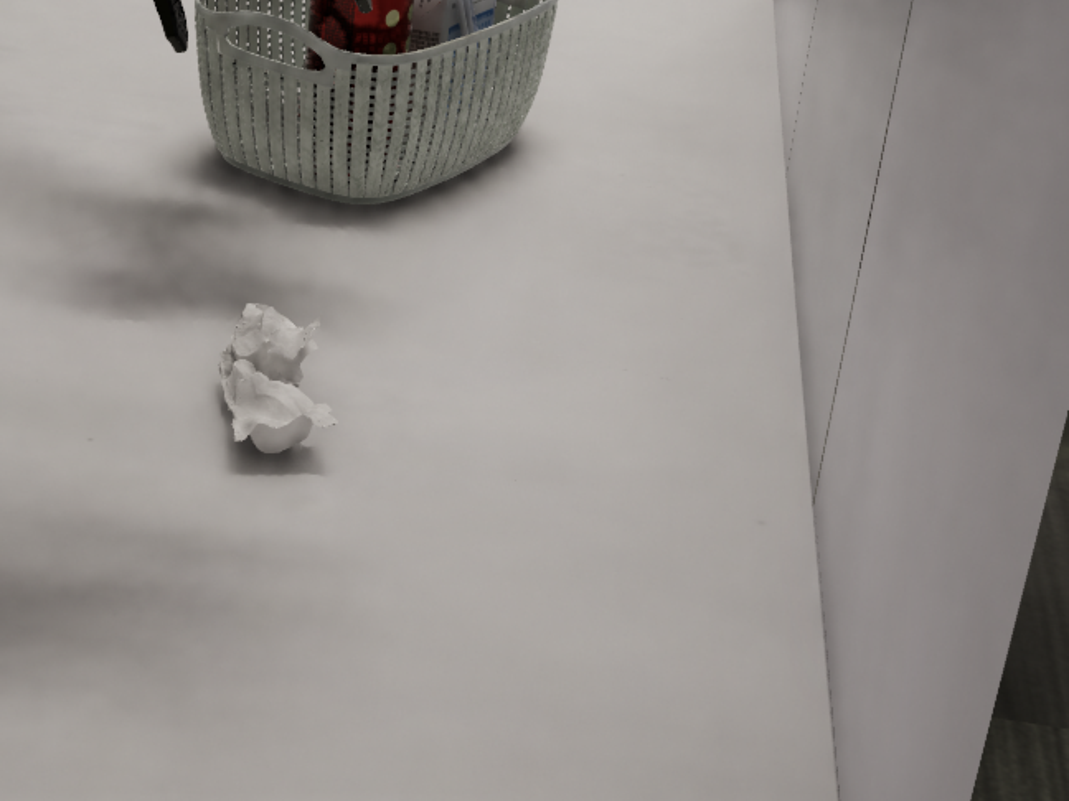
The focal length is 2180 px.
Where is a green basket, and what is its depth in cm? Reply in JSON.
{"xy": [513, 76], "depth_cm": 126.4}
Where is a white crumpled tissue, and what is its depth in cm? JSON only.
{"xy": [254, 363], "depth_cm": 98.7}
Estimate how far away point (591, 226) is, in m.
1.221
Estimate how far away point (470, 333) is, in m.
1.082
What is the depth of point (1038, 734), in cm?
211.1
